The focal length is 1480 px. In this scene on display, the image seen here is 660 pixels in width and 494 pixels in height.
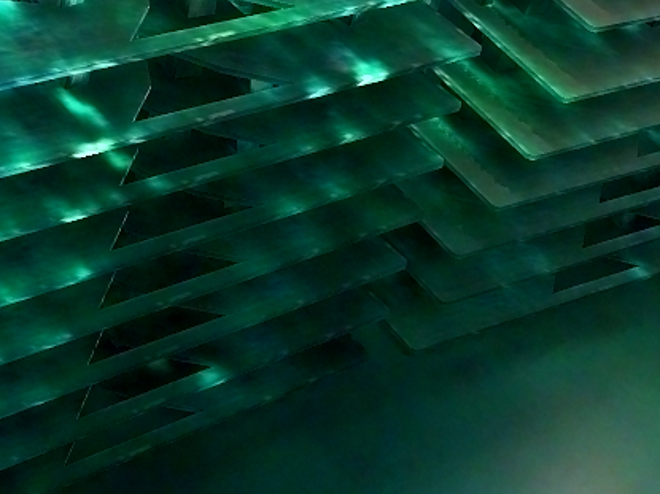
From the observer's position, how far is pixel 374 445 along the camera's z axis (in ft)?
1.421

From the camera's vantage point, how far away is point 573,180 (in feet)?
1.487

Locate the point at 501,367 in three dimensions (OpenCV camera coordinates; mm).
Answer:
(54, 38, 476)

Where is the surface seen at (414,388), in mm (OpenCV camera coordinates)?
(26, 43, 457)

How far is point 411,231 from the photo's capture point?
1.566ft

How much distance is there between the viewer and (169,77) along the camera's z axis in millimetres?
375

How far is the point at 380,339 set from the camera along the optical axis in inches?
18.56

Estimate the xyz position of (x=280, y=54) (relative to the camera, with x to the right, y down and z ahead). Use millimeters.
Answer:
(-12, -47, 361)

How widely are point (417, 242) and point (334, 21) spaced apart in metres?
0.112

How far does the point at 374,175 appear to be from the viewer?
39.8 centimetres

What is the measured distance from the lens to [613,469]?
17.78 inches

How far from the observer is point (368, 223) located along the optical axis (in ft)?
1.354

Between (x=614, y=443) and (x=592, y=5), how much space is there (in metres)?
0.137

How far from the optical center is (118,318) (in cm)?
35.6
